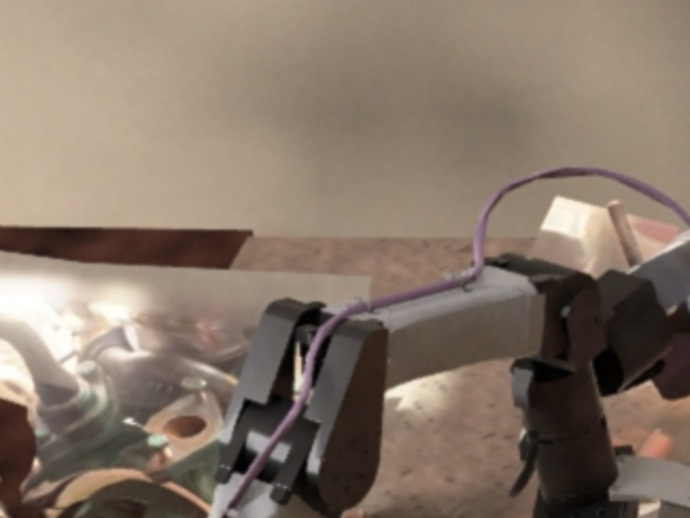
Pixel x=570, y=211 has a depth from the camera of 485 cm.
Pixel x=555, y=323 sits 439 cm from the camera.
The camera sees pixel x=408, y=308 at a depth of 430 cm.
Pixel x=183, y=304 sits 465 cm from the camera.
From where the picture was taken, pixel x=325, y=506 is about 423 cm away.
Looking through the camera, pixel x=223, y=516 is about 423 cm away.
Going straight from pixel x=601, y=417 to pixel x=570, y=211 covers 41 cm.
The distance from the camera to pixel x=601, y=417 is 447 cm.
